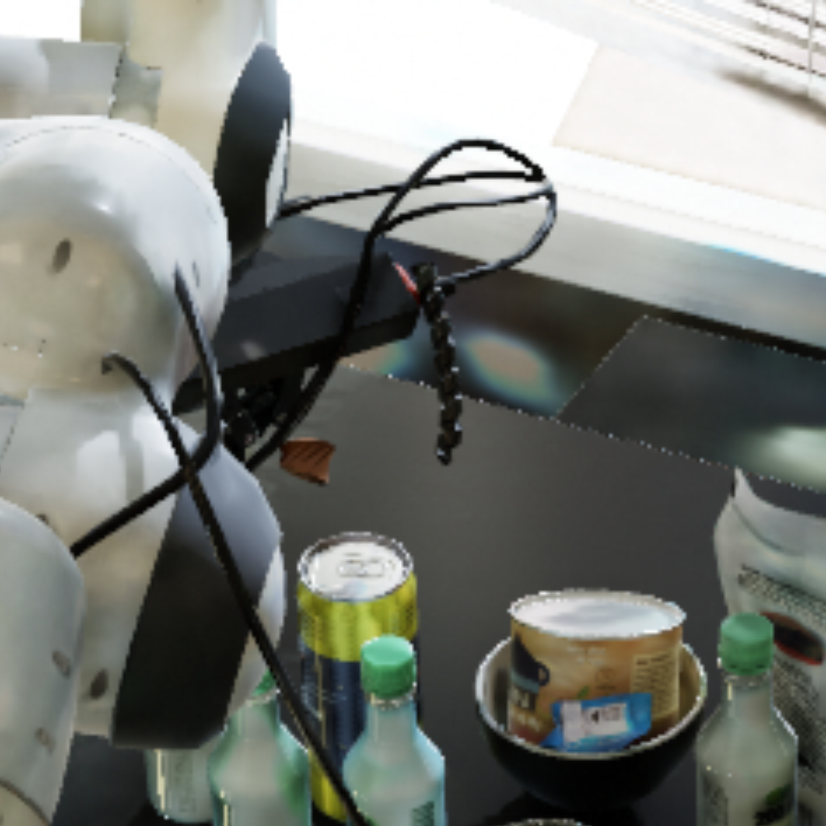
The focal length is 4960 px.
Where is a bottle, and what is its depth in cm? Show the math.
Location: (754, 750)
Edge pixels: (697, 791), (794, 791)
Span in pixels = 794 - 697 = 97 px
Real span ≈ 4.6 cm
Distance from the camera = focal length × real span / span in pixels = 4960 × 4.6 / 97 = 235.2 cm
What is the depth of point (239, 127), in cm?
208.5
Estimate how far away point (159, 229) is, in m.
1.797
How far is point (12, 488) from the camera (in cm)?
173.5
